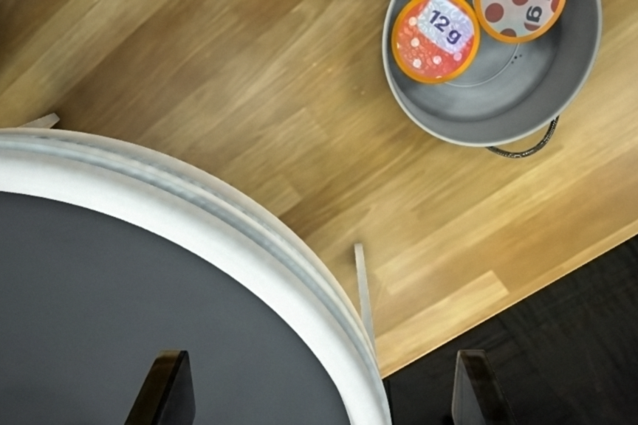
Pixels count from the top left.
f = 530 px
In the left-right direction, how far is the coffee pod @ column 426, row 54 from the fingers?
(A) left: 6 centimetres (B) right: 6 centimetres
B

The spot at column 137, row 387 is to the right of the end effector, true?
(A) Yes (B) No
B

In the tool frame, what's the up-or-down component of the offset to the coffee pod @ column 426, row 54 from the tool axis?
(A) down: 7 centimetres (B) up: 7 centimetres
B

